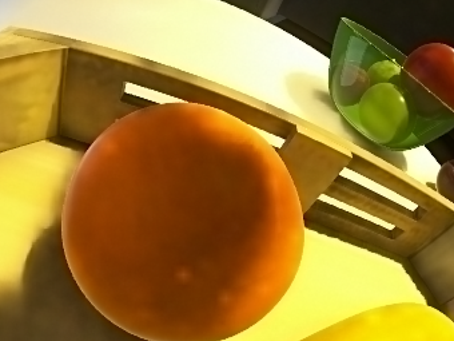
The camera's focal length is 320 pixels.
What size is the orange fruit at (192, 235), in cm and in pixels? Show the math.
True size ~ 6.0 cm
Edges: (96, 139), (269, 312)
Apparent size = sqrt((269 - 96)**2 + (312 - 139)**2) = 245 px
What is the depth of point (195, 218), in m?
0.06
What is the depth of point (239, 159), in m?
0.07
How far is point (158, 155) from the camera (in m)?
0.07
